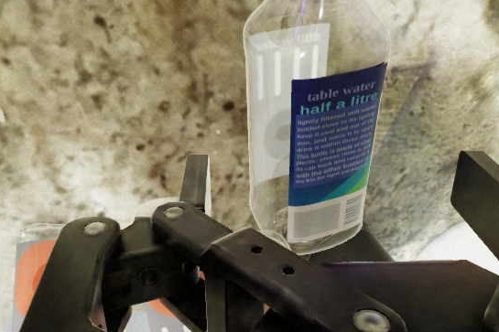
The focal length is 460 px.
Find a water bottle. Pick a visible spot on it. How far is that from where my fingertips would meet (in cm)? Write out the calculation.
Where the fingertips would meet: pixel (325, 161), depth ~ 17.4 cm
Water bottle: pixel (332, 94), depth ~ 20.7 cm
Ahead = object depth - fingertip depth = 20.7 - 17.4 = 3.3 cm
Right of the fingertips ~ 0.9 cm
Down from the fingertips ~ -3.0 cm
Total distance = sqrt(ahead**2 + right**2 + down**2) = sqrt(3.3**2 + 0.9**2 + (-3.0)**2) = 4.5 cm
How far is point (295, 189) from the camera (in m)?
0.236
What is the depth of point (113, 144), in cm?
25.3
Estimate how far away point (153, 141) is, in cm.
26.1
